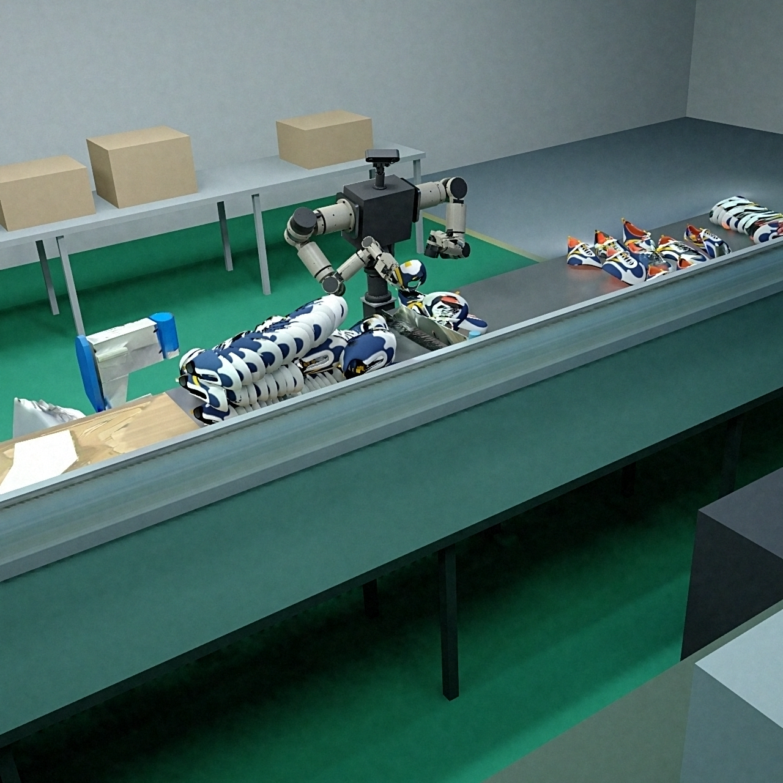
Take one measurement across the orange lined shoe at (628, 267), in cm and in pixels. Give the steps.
Physical size: about 22.3 cm
Edge pixels: (606, 255), (646, 278)
Apparent size = sqrt((646 - 606)^2 + (278 - 255)^2) = 46 px
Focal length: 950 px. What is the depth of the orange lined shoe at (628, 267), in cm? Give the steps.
Depth = focal length * physical size / apparent size = 950 * 22.3 / 46 = 460.5 cm
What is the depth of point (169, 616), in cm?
265.9
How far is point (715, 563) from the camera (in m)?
2.916
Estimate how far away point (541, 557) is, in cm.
396.9
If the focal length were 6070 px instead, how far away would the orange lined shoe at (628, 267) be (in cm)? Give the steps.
Depth = focal length * physical size / apparent size = 6070 * 22.3 / 46 = 2942.6 cm
